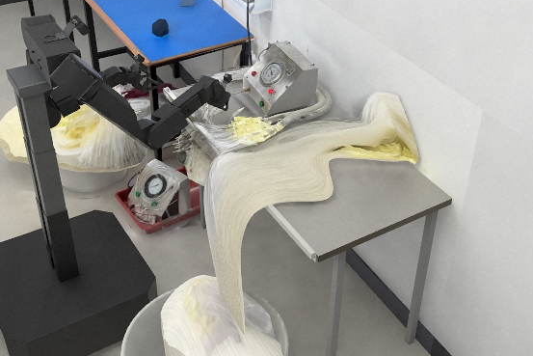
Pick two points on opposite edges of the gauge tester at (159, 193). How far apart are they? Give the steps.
Actual size: about 28.7 cm
Endpoints: (144, 217), (175, 169)
Size in the image = sqrt((175 - 144)^2 + (217 - 169)^2) = 57 px
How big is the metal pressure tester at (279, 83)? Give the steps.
Actual size: about 29.0 cm
Endpoints: (259, 106), (304, 56)
Size in the image = sqrt((304 - 259)^2 + (106 - 56)^2) = 67 px
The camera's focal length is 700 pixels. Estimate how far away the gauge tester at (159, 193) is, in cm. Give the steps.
Depth = focal length * actual size / size in the image = 700 * 28.7 / 57 = 352.5 cm
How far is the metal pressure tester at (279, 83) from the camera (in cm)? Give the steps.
Depth = focal length * actual size / size in the image = 700 * 29.0 / 67 = 303.0 cm
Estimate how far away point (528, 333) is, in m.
2.354
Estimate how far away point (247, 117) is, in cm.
292.0
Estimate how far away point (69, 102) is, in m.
2.776
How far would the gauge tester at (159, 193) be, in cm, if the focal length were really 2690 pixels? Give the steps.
Depth = focal length * actual size / size in the image = 2690 * 28.7 / 57 = 1354.4 cm
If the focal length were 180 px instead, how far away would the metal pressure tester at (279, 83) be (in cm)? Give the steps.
Depth = focal length * actual size / size in the image = 180 * 29.0 / 67 = 77.9 cm
